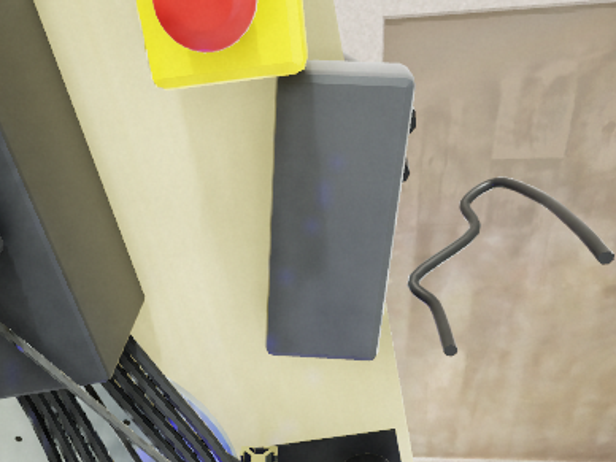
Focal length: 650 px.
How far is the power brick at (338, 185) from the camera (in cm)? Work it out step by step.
Physical size ≈ 15.9 cm
Endpoints: (329, 358), (346, 62)
Size in the image = sqrt((346 - 329)^2 + (358 - 62)^2) = 296 px
Depth = focal length * physical size / size in the image = 650 * 15.9 / 296 = 34.9 cm
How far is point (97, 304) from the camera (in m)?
0.323
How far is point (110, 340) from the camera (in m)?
0.330
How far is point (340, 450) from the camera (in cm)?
44.2
